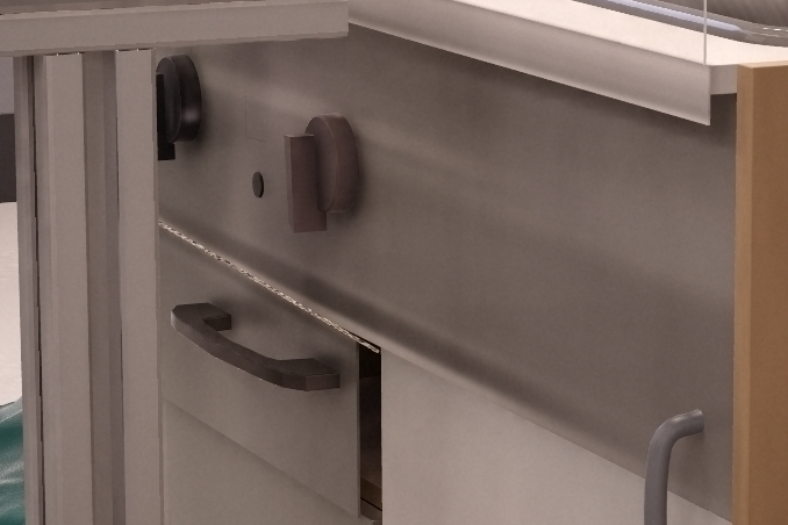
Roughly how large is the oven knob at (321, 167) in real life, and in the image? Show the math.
True size ~ 5.0 cm
Edges: (319, 115), (325, 229)
Size in the image = sqrt((325 - 319)**2 + (229 - 115)**2) = 114 px
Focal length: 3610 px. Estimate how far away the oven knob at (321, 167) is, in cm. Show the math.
Depth = focal length * true size / size in the image = 3610 * 5.0 / 114 = 158.3 cm
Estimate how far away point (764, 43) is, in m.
1.228
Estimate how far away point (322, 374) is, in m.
1.533
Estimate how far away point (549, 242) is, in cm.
133.3
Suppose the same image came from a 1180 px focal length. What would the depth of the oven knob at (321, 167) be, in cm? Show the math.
Depth = focal length * true size / size in the image = 1180 * 5.0 / 114 = 51.8 cm
